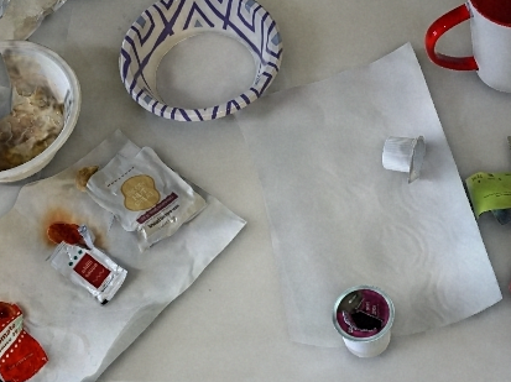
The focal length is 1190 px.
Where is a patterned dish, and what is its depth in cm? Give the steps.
Pixel: (197, 47)
Endpoints: (120, 54), (282, 54)
Span in pixels = 282 − 120 = 162 px
True span ≈ 15.2 cm
Depth = focal length × true span ÷ span in pixels = 1190 × 15.2 ÷ 162 = 111.7 cm
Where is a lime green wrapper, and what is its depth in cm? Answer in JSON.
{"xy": [505, 208], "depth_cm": 99.8}
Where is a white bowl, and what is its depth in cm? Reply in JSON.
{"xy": [26, 56], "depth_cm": 111.3}
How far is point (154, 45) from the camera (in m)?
1.14
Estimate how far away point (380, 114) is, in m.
1.09
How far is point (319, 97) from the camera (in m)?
1.11
